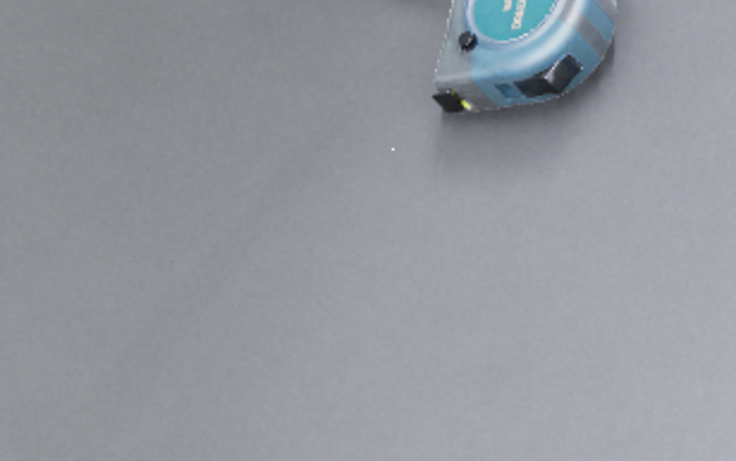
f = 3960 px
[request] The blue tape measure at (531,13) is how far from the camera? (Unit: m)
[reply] It's about 1.44 m away.
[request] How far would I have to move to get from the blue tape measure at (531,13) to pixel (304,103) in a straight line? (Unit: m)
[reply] 0.11 m or so.
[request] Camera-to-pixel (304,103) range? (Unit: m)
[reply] I'd estimate 1.51 m.
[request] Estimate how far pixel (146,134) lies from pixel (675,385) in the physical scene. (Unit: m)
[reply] Close to 0.27 m.
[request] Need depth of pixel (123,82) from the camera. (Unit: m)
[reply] Roughly 1.56 m.
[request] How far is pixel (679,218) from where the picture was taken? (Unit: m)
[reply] Pixel (679,218) sits about 1.41 m away.
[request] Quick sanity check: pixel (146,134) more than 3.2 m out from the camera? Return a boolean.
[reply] false
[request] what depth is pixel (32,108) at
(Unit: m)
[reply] Roughly 1.57 m from the viewpoint.
